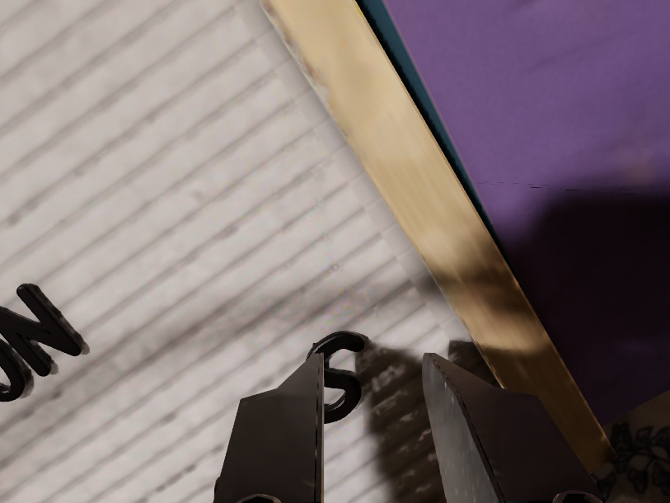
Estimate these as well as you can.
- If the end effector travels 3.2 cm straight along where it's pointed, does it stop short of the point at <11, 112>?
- no
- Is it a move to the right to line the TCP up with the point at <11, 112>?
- no
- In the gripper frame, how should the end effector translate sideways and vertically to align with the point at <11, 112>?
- left 6.9 cm and up 4.8 cm
